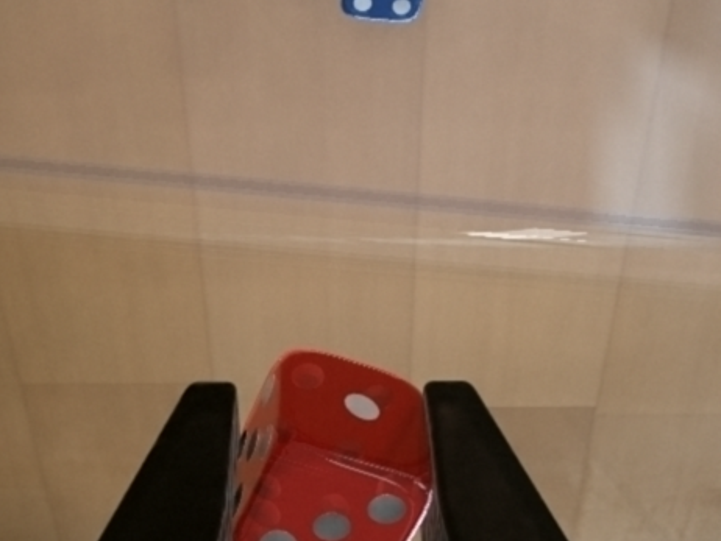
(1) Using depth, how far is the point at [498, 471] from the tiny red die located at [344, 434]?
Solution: 1.2 cm
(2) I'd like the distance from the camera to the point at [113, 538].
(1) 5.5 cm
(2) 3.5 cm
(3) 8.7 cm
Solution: 3
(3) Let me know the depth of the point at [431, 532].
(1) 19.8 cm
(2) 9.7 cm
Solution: 2
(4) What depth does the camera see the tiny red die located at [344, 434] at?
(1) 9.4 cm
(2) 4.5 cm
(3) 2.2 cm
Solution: 1
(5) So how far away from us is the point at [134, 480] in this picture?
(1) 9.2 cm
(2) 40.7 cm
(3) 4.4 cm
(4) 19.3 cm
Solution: 1
